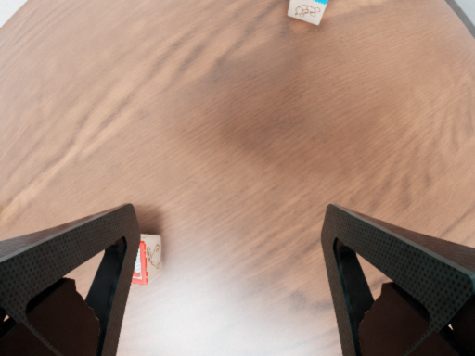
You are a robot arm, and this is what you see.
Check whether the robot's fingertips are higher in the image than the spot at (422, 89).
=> no
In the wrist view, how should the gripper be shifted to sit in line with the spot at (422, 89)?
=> right 7.1 inches, up 1.9 inches
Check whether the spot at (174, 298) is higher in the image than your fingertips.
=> no
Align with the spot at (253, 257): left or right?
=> right
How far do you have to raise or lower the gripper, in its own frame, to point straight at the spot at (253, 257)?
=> down 3.0 inches
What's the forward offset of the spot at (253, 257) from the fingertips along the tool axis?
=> 2.4 inches
